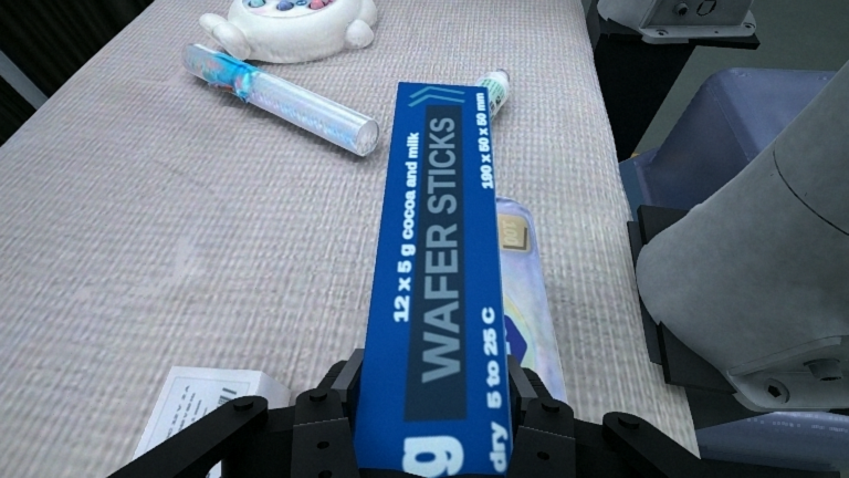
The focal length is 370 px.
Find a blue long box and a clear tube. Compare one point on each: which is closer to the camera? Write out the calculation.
Blue long box: pixel (429, 272), depth ≈ 14.2 cm
Clear tube: pixel (244, 75), depth ≈ 44.8 cm
Compare the depths: 14.2 < 44.8
Closer: blue long box
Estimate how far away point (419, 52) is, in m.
0.543
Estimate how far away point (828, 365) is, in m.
0.243
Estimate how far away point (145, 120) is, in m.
0.470
